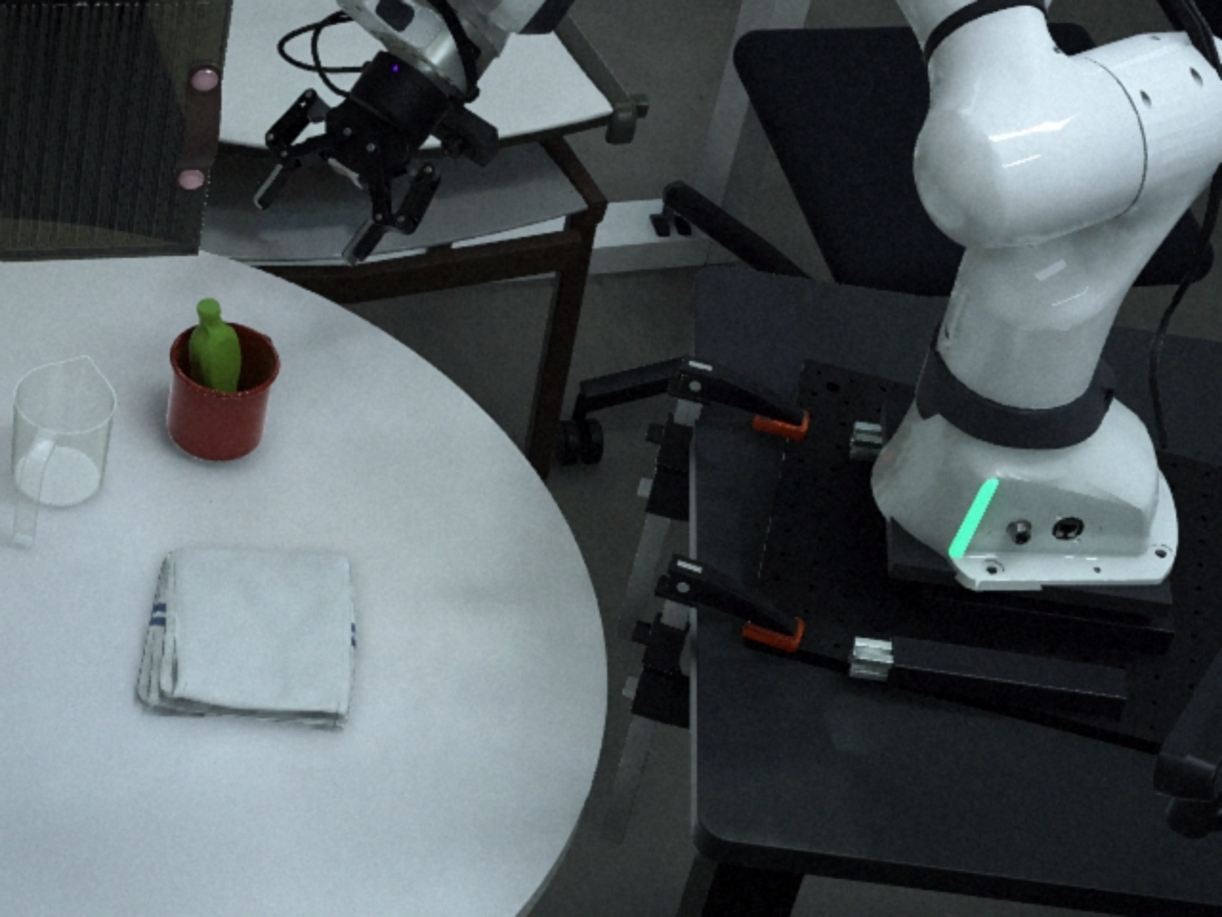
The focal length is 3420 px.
[INFO] range to the green bottle: 9 feet.
